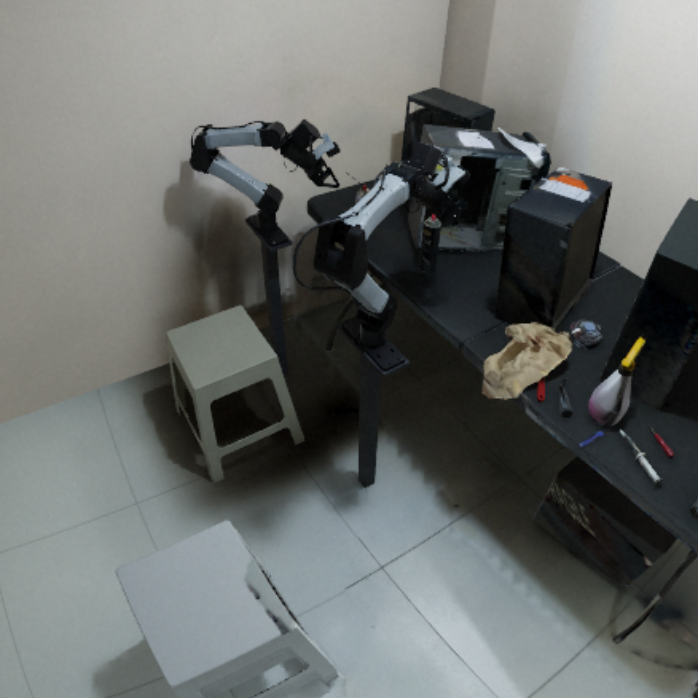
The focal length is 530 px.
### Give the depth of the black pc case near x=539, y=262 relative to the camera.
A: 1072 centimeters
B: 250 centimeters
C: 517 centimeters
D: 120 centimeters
D: 120 centimeters

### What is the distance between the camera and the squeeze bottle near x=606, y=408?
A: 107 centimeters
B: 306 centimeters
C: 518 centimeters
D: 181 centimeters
A: 107 centimeters

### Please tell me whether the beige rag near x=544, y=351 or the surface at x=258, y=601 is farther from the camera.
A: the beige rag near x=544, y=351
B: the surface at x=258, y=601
A: the beige rag near x=544, y=351

